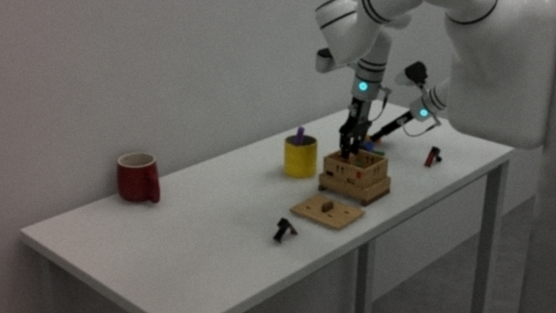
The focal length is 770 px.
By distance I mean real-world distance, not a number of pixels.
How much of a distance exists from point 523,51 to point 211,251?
661 mm

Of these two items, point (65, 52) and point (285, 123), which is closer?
point (65, 52)

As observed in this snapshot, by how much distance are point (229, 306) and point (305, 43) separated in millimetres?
925

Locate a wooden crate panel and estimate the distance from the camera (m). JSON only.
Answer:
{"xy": [373, 175], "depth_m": 1.635}

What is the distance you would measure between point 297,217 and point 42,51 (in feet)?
1.953

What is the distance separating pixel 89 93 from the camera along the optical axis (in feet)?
5.137

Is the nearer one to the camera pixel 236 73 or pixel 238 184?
pixel 238 184

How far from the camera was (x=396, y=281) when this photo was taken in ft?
8.971

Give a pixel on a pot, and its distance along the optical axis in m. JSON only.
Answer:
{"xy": [307, 158], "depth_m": 1.740}

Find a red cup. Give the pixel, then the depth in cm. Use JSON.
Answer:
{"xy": [142, 172], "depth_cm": 160.2}

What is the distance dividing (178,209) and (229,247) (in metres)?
0.196

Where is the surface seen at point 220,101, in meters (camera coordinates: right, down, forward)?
(-0.137, -0.131, 1.845)

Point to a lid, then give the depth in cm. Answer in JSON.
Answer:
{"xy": [335, 212], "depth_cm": 158.2}

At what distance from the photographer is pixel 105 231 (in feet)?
4.982

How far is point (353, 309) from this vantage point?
101.13 inches

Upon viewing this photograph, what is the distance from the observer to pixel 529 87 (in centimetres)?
123.0

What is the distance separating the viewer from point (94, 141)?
160.8 cm

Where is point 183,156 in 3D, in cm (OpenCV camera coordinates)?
(-22.1, 0.1, 180.6)

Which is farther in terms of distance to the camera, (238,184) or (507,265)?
(507,265)

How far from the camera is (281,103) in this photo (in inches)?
79.17

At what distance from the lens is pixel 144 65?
164.7cm
